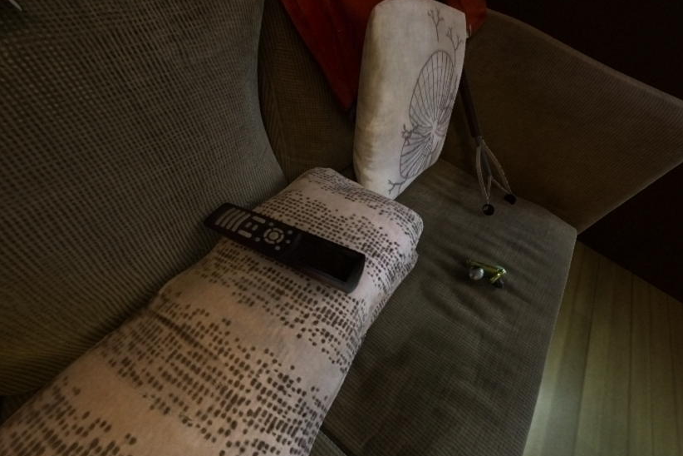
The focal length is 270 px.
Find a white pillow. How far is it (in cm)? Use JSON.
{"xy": [403, 93], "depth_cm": 49.3}
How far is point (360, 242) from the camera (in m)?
0.397
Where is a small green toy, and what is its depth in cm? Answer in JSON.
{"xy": [480, 266], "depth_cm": 59.0}
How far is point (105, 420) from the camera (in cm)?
24.4
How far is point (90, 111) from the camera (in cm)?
25.9
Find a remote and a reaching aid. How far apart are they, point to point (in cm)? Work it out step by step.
Remote: at (285, 240), depth ≈ 35.4 cm
Reaching aid: at (474, 130), depth ≈ 71.9 cm
Offset across the image ≈ 52.1 cm
Depth offset = 71.9 - 35.4 = 36.5 cm
Total distance = √(offset across the image² + depth offset²) = √(52.1² + 36.5²) = 63.6 cm
